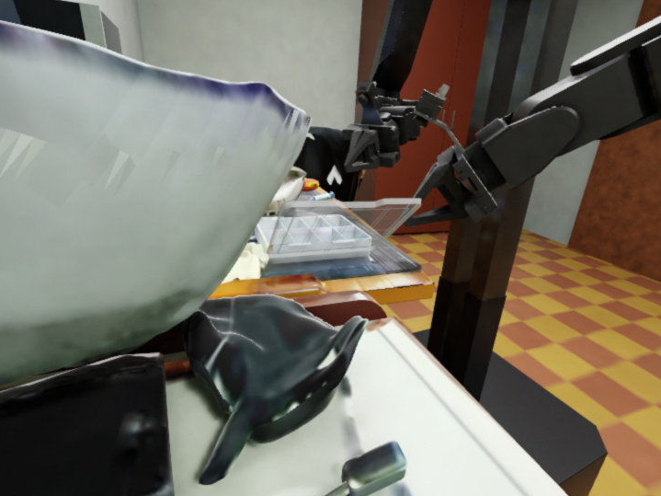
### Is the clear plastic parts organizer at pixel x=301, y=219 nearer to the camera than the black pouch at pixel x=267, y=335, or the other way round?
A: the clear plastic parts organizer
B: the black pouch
B

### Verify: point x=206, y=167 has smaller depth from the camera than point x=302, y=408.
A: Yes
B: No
A

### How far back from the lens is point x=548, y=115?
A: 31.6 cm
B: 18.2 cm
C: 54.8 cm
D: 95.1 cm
A

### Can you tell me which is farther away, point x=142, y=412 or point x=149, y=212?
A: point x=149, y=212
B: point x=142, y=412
B

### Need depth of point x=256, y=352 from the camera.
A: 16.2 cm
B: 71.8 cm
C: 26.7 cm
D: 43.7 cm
A

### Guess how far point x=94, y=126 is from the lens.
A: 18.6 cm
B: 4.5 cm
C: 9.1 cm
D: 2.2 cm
C

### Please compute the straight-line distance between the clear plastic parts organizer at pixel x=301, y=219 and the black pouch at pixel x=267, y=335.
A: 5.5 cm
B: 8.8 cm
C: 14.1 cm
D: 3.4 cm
C

